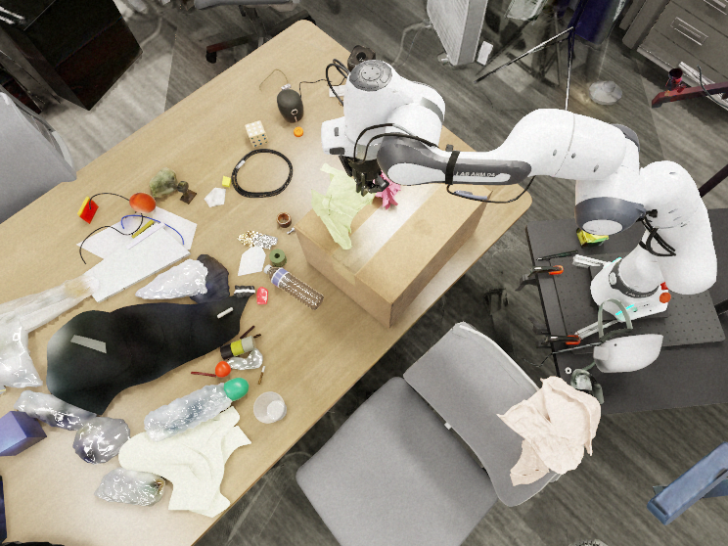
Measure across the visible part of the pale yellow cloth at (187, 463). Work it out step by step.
Actual size ≈ 22.9 cm
Edge pixels: (179, 433), (203, 514)
Size in pixels = √((203 − 179)² + (514 − 433)²) = 84 px
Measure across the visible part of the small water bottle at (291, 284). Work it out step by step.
Actual size ≈ 20.3 cm
Edge pixels: (268, 269), (320, 304)
Size in pixels = √((320 − 268)² + (304 − 269)²) = 63 px
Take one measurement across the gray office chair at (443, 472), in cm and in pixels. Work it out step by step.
Actual size ≈ 51.5 cm
Edge pixels: (378, 389), (481, 520)
Size in pixels = √((481 − 378)² + (520 − 389)²) = 167 px
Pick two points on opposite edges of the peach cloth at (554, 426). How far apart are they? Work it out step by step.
Actual size ≈ 18.3 cm
Edge pixels: (519, 434), (599, 417)
Size in pixels = √((599 − 519)² + (434 − 417)²) = 82 px
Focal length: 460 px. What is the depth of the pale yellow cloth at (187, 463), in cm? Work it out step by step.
Distance from the camera = focal length × actual size ÷ size in pixels = 460 × 22.9 ÷ 84 = 125.4 cm
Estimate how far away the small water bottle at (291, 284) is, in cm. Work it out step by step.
Distance from the camera = focal length × actual size ÷ size in pixels = 460 × 20.3 ÷ 63 = 148.2 cm
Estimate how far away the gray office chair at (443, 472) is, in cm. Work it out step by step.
Distance from the camera = focal length × actual size ÷ size in pixels = 460 × 51.5 ÷ 167 = 141.9 cm
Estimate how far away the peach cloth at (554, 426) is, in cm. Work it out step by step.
Distance from the camera = focal length × actual size ÷ size in pixels = 460 × 18.3 ÷ 82 = 102.7 cm
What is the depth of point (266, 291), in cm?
147.2
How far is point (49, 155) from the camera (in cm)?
151.2
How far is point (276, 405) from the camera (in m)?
1.346
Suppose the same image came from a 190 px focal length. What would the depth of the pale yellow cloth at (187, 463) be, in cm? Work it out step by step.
Distance from the camera = focal length × actual size ÷ size in pixels = 190 × 22.9 ÷ 84 = 51.8 cm
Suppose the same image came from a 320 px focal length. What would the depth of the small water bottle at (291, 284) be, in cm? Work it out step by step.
Distance from the camera = focal length × actual size ÷ size in pixels = 320 × 20.3 ÷ 63 = 103.1 cm
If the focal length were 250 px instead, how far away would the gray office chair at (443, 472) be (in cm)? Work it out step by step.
Distance from the camera = focal length × actual size ÷ size in pixels = 250 × 51.5 ÷ 167 = 77.1 cm
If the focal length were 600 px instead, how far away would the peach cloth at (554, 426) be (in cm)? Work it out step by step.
Distance from the camera = focal length × actual size ÷ size in pixels = 600 × 18.3 ÷ 82 = 133.9 cm
